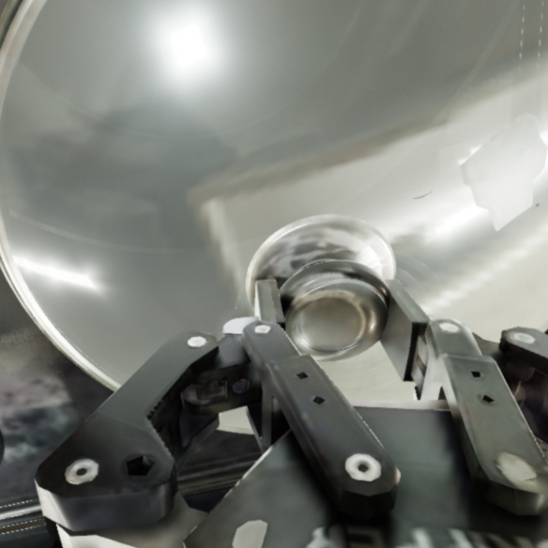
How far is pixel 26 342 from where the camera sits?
13.16 inches

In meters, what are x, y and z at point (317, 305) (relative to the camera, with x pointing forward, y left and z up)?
(0.152, -0.015, -0.011)

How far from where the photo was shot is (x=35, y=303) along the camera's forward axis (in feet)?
0.648

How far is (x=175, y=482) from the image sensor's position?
78mm

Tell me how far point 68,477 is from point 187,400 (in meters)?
0.048

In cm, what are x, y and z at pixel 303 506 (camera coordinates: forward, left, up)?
(7.3, -0.5, -3.9)

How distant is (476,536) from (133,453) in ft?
0.192

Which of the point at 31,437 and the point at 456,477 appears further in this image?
the point at 31,437

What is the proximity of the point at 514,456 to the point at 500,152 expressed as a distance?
0.380 feet

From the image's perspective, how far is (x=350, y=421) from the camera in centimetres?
8.2

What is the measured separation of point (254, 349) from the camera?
0.113 metres

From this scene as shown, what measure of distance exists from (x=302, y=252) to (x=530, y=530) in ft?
0.361

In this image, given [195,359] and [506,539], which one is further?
[195,359]

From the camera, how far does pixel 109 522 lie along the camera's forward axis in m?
0.072

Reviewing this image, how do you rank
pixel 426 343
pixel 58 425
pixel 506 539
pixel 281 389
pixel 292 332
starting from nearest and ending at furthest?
pixel 506 539, pixel 281 389, pixel 426 343, pixel 292 332, pixel 58 425

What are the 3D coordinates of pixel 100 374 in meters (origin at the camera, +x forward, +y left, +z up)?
(0.227, 0.092, -0.054)

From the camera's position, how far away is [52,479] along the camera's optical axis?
0.072 metres

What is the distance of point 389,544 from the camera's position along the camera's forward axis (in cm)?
6.5

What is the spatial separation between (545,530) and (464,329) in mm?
63

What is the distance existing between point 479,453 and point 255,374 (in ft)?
0.200

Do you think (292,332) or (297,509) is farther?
(292,332)

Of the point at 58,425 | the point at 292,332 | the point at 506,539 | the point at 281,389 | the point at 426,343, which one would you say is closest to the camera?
the point at 506,539

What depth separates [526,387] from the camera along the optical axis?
0.131 m
